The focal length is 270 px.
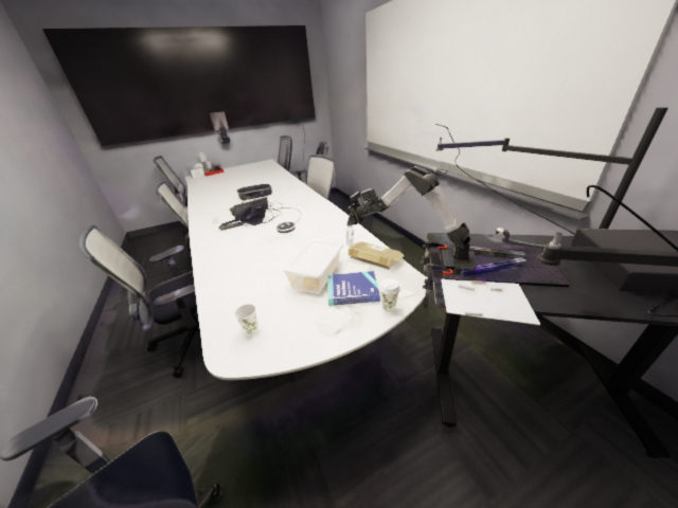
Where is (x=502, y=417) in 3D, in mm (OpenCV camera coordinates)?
(886, 886, 1483)

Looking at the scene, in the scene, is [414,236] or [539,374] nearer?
[539,374]

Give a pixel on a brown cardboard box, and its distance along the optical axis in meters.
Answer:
(368,254), 1.527 meters

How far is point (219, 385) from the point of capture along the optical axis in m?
1.769

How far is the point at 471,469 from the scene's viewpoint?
51.19 inches

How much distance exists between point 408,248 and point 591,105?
1854 millimetres

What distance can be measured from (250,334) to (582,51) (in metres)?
2.056

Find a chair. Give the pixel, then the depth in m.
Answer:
(177, 292), 1.620 m

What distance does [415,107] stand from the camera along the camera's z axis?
2.464 metres

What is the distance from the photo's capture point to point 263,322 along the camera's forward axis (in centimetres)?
122.1

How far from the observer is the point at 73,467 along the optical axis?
1.433 meters

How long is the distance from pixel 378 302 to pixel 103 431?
1.762 metres

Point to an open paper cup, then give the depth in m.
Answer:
[245,310], 1.171 m

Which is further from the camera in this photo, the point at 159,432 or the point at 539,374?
the point at 539,374

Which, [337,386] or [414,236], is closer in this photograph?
[337,386]

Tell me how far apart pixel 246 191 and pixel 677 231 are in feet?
9.059

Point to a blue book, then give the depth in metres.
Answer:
(351, 290), 1.294 metres

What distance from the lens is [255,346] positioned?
1.109 meters

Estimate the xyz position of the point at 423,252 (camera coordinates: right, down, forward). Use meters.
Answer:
(0.898, -0.017, 2.922)

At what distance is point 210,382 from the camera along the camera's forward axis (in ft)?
5.884

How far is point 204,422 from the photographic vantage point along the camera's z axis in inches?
62.07
